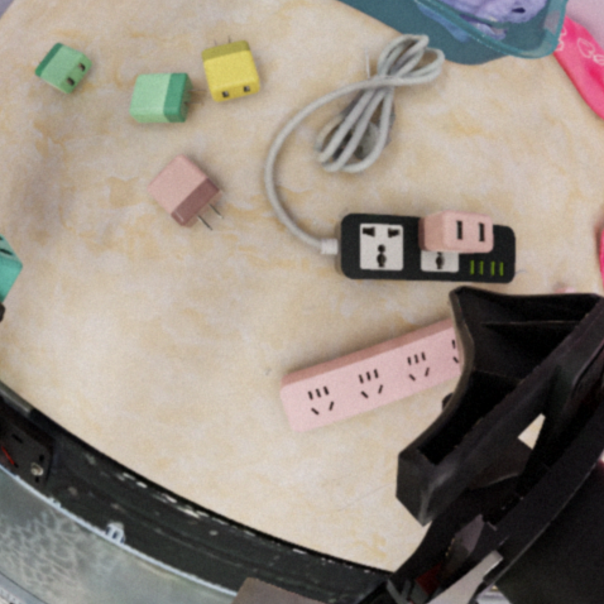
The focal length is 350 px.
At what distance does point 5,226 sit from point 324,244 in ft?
1.03

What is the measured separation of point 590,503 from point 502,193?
29.9 cm

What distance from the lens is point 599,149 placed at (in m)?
0.30

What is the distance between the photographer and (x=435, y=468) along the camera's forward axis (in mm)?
63

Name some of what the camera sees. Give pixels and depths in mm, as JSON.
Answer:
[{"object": "bundled grey cable", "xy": [354, 135], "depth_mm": 236}, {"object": "teal plug", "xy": [3, 264], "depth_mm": 144}, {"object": "pink power strip", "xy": [417, 369], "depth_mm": 273}, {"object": "green plug", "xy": [148, 95], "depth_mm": 233}, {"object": "pink plug", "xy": [191, 201], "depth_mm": 246}, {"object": "black power strip", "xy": [364, 258], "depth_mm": 257}]

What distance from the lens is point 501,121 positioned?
28.4cm

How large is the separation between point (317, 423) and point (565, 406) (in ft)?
0.71

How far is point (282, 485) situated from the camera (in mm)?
308

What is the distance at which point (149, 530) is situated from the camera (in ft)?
1.00

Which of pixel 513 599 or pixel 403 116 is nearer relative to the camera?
pixel 513 599

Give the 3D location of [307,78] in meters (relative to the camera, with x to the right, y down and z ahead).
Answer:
(0.010, -0.197, 0.267)

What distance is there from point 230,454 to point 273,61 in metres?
0.36

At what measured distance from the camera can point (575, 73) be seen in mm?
269

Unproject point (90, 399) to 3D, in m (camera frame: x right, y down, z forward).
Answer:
(-0.203, 0.094, 0.284)

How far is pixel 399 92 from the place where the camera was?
0.900ft

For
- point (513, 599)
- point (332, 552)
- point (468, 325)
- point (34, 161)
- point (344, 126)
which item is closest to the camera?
point (513, 599)

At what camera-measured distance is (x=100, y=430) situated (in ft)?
0.94

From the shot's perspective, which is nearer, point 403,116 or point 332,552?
point 403,116
